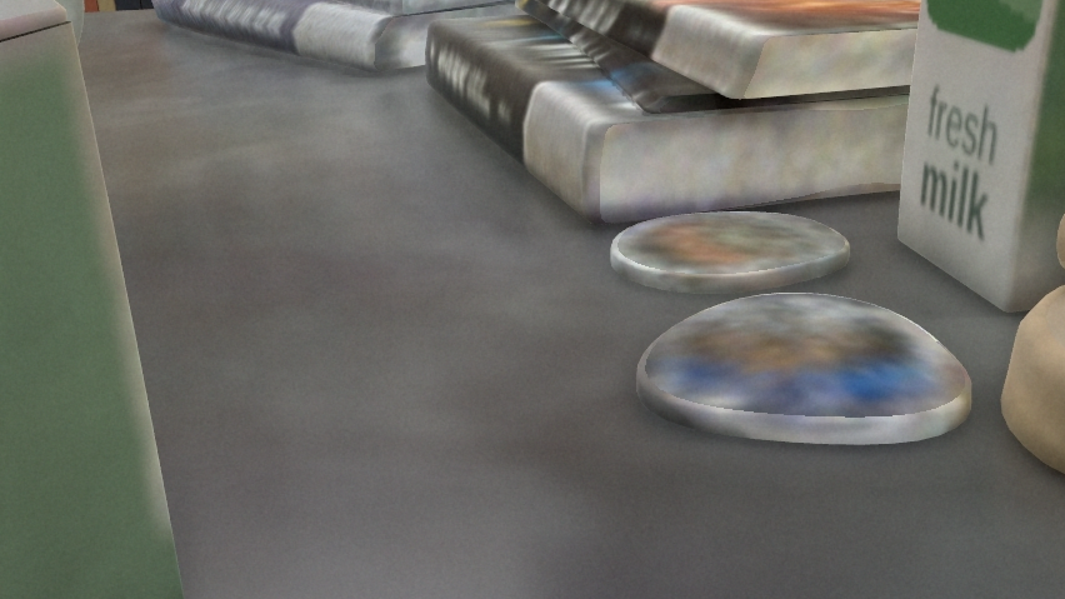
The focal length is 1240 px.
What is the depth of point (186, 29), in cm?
63.5
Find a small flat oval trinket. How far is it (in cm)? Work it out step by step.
Position in the image: (719, 240)
Edges: (610, 252), (849, 252)
Apparent size = 849 - 610 = 239 px
Real size ≈ 5.4 cm
Distance from the camera = focal length × real size / apparent size = 1240 × 5.4 / 239 = 28.0 cm
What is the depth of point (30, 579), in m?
0.13
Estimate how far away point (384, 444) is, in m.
0.20
